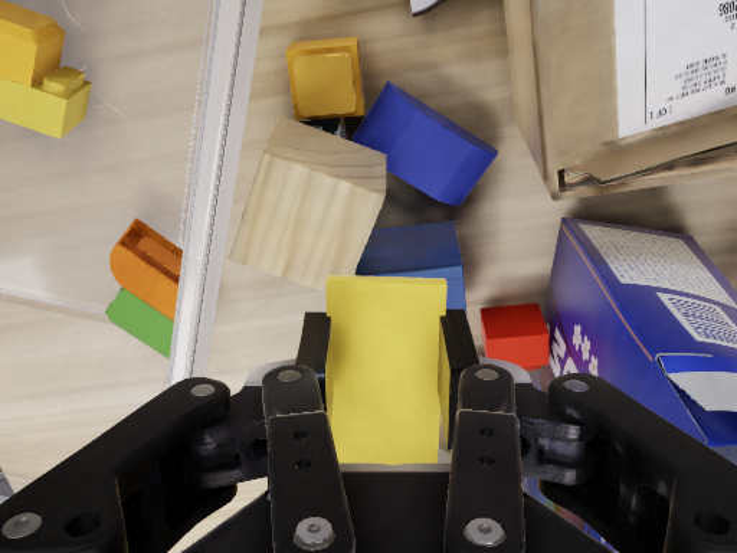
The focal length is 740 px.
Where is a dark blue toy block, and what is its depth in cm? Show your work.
Location: (439, 143)
Edges: (367, 112), (477, 182)
Size in the image = sqrt((477 - 367)^2 + (182 - 112)^2) = 130 px
Physical size ≈ 6.3 cm
Distance = focal length * physical size / size in the image = 740 * 6.3 / 130 = 35.9 cm
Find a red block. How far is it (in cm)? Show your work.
Location: (501, 326)
Edges: (482, 341), (548, 335)
Size in the image = sqrt((548 - 482)^2 + (341 - 335)^2) = 66 px
Physical size ≈ 3.4 cm
Distance = focal length * physical size / size in the image = 740 * 3.4 / 66 = 38.1 cm
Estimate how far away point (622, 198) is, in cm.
38.0
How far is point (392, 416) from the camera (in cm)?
20.9
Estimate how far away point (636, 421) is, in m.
0.14
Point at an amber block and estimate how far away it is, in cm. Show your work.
Location: (310, 65)
Edges: (322, 40), (329, 117)
Size in the image = sqrt((329 - 322)^2 + (117 - 40)^2) = 77 px
Physical size ≈ 3.5 cm
Distance = focal length * physical size / size in the image = 740 * 3.5 / 77 = 33.6 cm
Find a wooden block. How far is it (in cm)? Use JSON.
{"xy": [326, 208], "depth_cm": 29.8}
